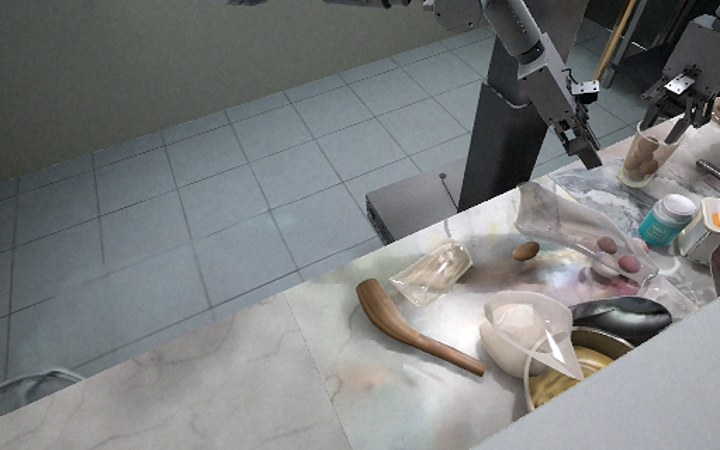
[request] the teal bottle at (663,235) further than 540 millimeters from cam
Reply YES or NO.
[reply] YES
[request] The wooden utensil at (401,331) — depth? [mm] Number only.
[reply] 691
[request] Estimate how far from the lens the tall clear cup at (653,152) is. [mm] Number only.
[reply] 821
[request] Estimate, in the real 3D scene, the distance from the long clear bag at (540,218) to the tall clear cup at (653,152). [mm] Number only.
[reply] 346
